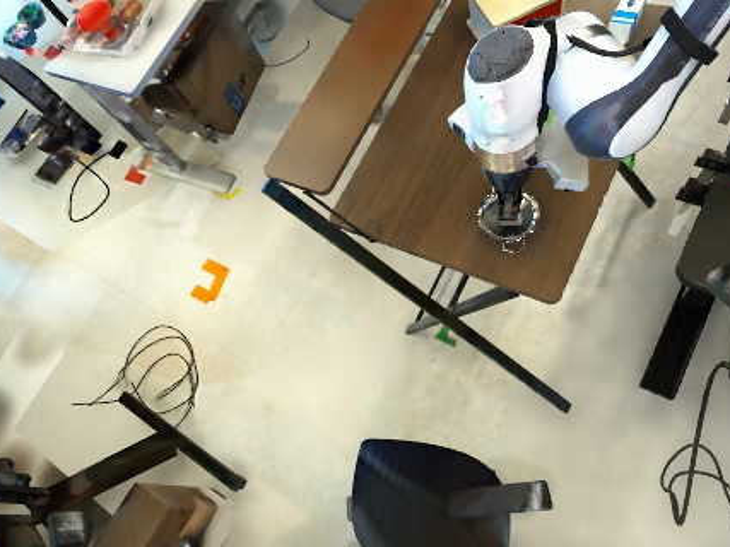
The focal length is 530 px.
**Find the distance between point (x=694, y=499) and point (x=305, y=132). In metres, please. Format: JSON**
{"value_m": 1.25}

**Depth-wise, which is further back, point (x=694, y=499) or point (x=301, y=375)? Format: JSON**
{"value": "point (x=301, y=375)"}

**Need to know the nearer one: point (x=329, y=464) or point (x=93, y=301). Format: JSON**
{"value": "point (x=329, y=464)"}

